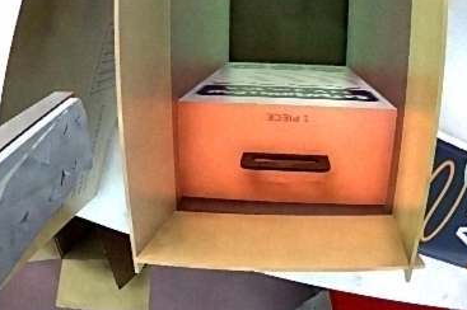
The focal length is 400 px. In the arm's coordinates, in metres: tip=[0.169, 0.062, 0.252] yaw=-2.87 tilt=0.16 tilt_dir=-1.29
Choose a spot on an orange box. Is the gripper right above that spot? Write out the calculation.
Orange box: pixel (248, 128)
Going straight down, the gripper lands at: (285, 42)
Error right in the picture ≈ -0.016 m
Error up in the picture ≈ -0.032 m
Picture right, in the arm's axes = (cos(yaw), sin(yaw)) = (cos(-2.87), sin(-2.87)) = (-0.963, -0.268)
Picture up, in the arm's axes = (-sin(yaw), cos(yaw)) = (0.268, -0.963)
Move = error right × picture right + error up × picture up = -0.016 × (-0.963, -0.268) + (-0.032) × (0.268, -0.963) = (0.007, 0.035) m
New position = tip + move = (0.169, 0.062) + (0.007, 0.035) = (0.176, 0.097) m
Distance to move = √(0.007² + 0.035²) = 0.036 m
Lined up (within 0.02 m)? 0.036 ≥ 0.02, so no
